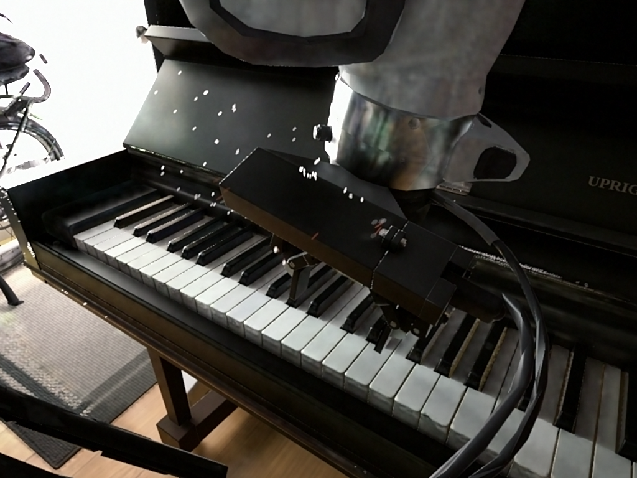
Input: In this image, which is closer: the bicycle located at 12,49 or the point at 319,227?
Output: The point at 319,227
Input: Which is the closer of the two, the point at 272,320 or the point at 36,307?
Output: The point at 272,320
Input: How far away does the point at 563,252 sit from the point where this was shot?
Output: About 38.4 cm
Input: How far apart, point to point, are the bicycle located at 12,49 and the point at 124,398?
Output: About 104.6 cm
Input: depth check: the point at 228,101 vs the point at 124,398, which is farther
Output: The point at 124,398
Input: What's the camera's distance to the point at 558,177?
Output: About 40.5 cm
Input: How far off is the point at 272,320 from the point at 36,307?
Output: About 152.4 cm
